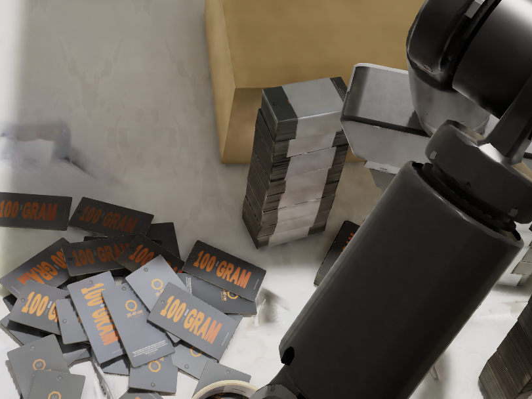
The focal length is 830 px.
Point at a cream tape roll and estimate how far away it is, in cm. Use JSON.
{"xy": [222, 386], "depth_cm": 84.2}
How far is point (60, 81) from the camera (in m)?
1.12
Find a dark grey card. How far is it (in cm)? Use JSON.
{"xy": [204, 335], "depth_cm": 88.9}
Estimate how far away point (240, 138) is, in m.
1.04
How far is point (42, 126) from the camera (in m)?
1.07
